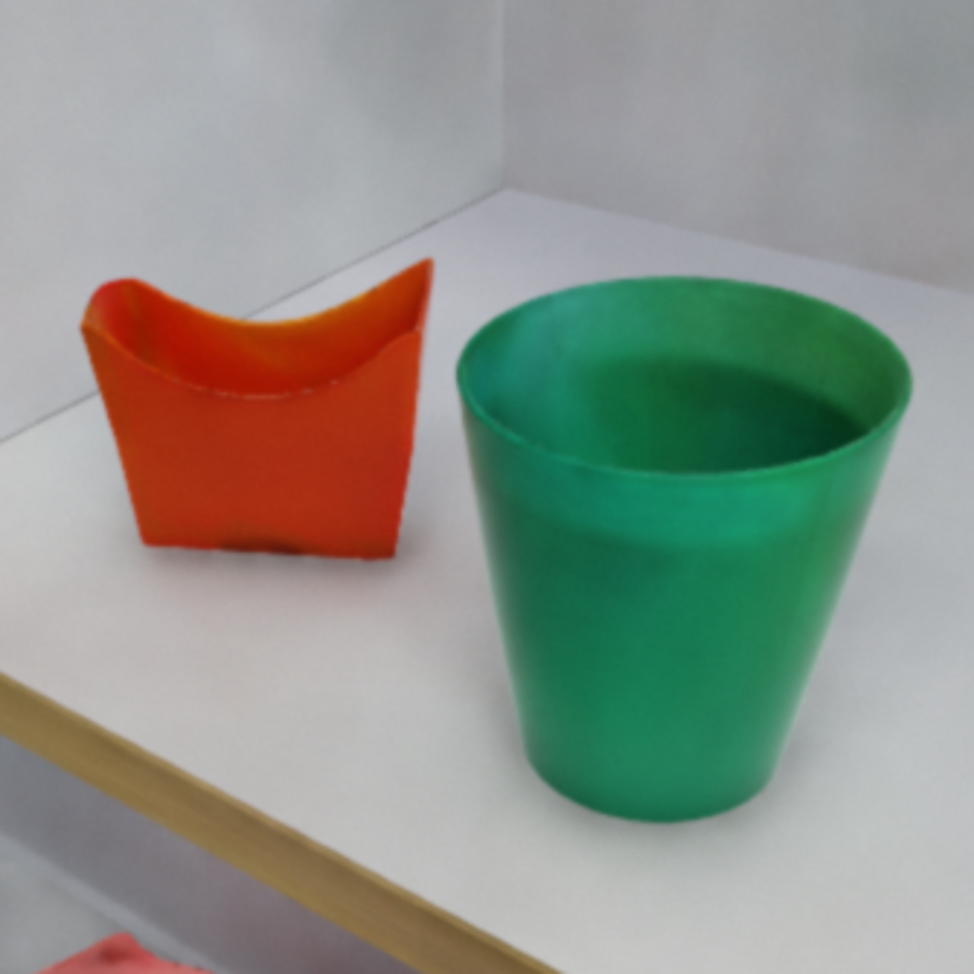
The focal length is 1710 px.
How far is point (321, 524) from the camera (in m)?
0.400
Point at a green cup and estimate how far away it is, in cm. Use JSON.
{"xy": [652, 556], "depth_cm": 27.9}
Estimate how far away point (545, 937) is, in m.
0.297
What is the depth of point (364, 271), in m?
0.561
